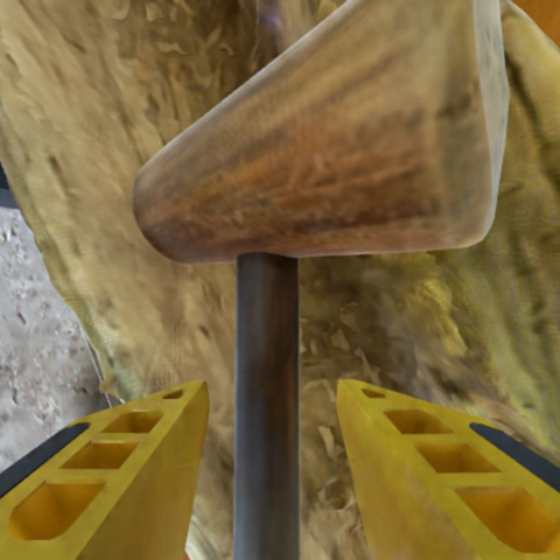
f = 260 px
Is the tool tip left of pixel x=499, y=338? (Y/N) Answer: Y.
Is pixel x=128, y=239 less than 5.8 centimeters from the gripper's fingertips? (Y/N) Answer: N.
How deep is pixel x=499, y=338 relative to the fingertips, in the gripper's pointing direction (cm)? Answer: 1.2 centimeters.
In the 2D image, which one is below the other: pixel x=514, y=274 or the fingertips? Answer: The fingertips.
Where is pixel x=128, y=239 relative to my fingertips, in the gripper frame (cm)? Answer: 6.6 centimeters left / 4.0 centimeters up / 5.1 centimeters forward.
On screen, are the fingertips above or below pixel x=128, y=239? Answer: Below.
